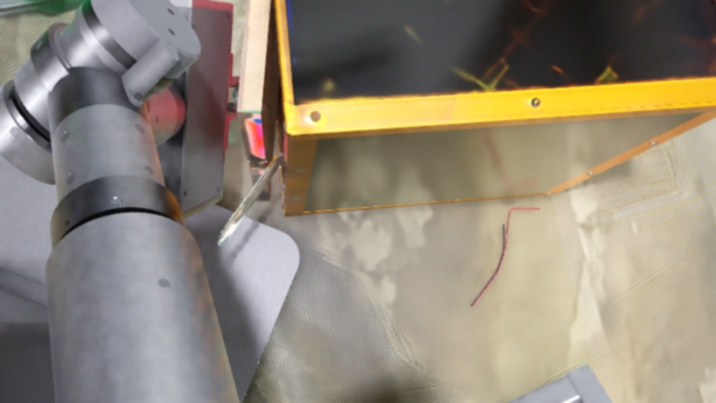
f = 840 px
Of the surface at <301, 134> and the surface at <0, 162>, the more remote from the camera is the surface at <0, 162>.
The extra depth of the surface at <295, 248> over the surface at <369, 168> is twenty-two centimetres.
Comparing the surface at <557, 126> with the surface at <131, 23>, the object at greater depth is the surface at <557, 126>.
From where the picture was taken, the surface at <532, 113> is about fifty-four centimetres away.
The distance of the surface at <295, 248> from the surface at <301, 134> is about thirty-nine centimetres.
